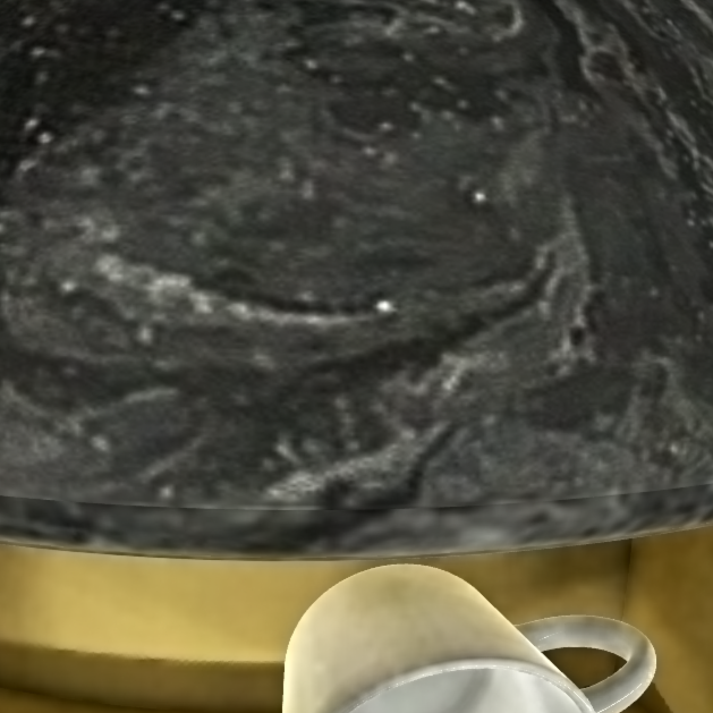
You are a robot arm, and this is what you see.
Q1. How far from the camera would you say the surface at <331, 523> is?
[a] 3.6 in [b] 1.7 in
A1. a

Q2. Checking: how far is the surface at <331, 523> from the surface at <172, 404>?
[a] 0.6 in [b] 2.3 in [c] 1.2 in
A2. c

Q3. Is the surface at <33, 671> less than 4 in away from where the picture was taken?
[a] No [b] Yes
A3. a

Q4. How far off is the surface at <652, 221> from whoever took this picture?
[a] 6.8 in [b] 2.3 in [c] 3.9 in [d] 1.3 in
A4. c

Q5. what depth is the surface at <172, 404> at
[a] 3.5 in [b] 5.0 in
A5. a

